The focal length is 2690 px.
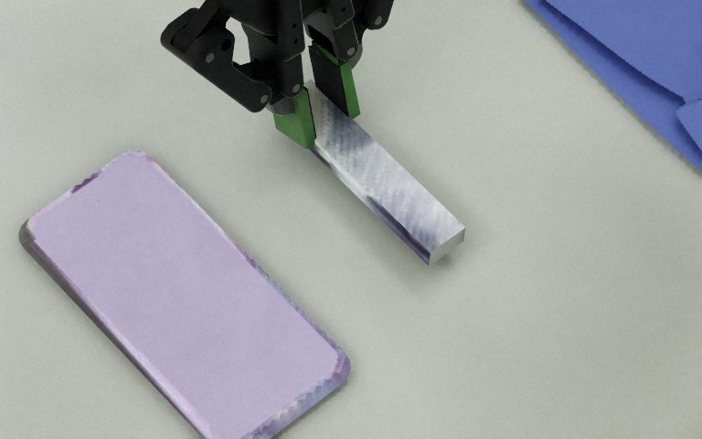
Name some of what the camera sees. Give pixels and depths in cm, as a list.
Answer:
- grey rectangular block (416, 224): 125.3 cm
- phone (174, 259): 125.2 cm

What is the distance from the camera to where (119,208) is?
49.81 inches

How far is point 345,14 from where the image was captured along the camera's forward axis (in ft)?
4.059

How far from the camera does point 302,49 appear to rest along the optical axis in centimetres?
122.9

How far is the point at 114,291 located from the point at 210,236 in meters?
0.053

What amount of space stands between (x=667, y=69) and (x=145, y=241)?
0.274 metres

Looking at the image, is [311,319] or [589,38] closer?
[311,319]

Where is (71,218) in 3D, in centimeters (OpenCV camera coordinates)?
(-13.1, -0.1, 126.1)

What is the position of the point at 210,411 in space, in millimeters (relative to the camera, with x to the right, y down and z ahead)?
(-63, 86, 1210)

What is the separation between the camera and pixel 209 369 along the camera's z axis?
4.006 feet

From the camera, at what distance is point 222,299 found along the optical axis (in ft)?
4.071

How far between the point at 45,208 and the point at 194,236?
7.1 cm

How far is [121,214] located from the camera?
1264 millimetres

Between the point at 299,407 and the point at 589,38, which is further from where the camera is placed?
the point at 589,38

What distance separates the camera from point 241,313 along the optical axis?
123.7 centimetres

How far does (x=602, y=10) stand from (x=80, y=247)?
0.292 meters

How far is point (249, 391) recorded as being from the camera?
3.989 ft

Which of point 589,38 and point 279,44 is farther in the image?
point 589,38
